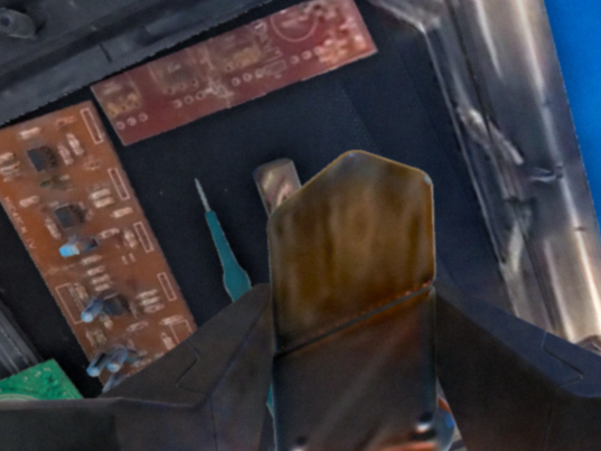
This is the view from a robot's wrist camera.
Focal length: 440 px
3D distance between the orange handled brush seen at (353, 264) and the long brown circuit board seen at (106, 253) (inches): 5.4
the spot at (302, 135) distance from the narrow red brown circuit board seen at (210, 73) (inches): 1.7
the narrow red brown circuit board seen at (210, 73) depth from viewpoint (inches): 6.9
